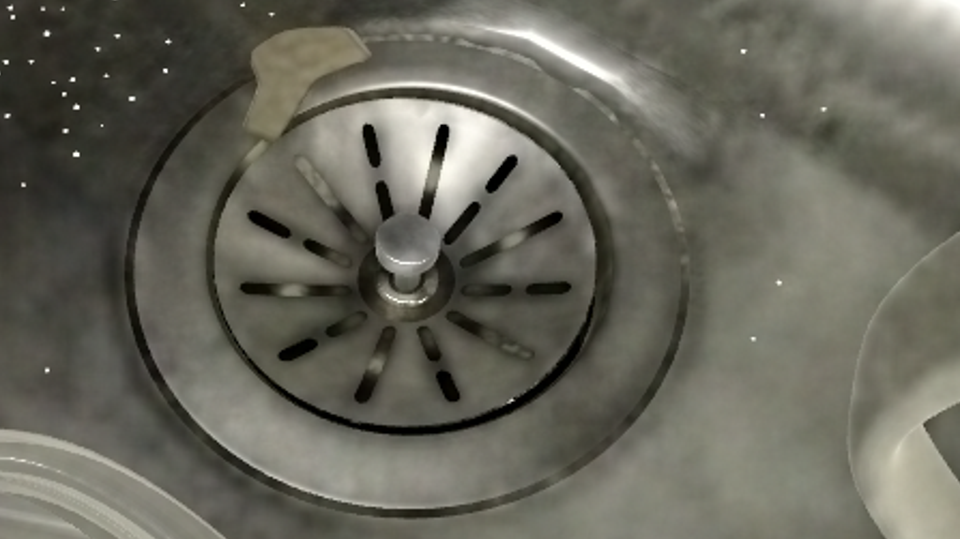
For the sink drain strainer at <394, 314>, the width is 3 inches.
